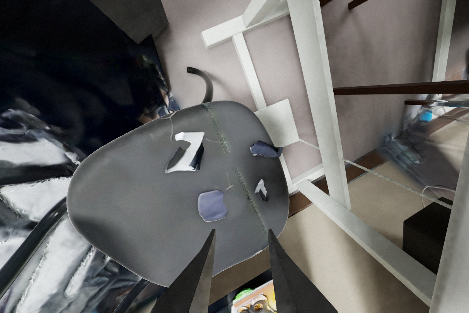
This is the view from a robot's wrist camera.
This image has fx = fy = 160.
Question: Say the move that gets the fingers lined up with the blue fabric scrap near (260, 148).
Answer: 3.9 cm to the right and 5.7 cm up

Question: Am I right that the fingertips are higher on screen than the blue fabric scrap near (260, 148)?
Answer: No

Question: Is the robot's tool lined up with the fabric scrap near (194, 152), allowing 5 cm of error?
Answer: No

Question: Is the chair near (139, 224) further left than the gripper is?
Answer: Yes

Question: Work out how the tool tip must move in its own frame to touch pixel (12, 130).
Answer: 35.3 cm to the left, 9.7 cm up and 10.8 cm forward

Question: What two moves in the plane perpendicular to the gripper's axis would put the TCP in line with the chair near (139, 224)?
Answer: 20.8 cm to the left and 9.5 cm down

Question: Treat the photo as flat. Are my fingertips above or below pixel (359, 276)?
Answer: Above

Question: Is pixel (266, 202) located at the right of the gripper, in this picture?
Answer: Yes

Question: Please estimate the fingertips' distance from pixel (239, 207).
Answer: Around 22.6 cm

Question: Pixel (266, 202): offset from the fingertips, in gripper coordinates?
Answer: 6.3 cm to the right, 8.1 cm down and 22.6 cm forward

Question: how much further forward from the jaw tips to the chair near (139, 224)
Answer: Around 15.8 cm

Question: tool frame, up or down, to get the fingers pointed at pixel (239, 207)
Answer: Down

